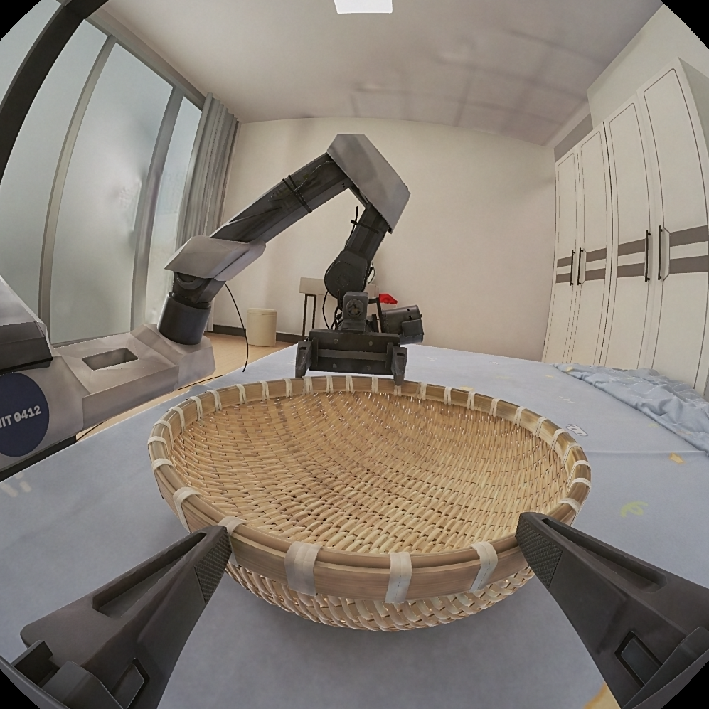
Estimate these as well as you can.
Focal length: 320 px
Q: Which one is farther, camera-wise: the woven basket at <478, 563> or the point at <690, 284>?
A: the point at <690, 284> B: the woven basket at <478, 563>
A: A
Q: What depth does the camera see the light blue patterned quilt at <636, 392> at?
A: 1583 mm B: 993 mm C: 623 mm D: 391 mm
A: C
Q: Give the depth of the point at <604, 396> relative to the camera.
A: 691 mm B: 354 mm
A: A
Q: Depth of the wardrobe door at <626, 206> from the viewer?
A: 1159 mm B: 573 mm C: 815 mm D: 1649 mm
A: A
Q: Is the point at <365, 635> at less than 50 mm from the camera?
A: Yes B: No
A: B
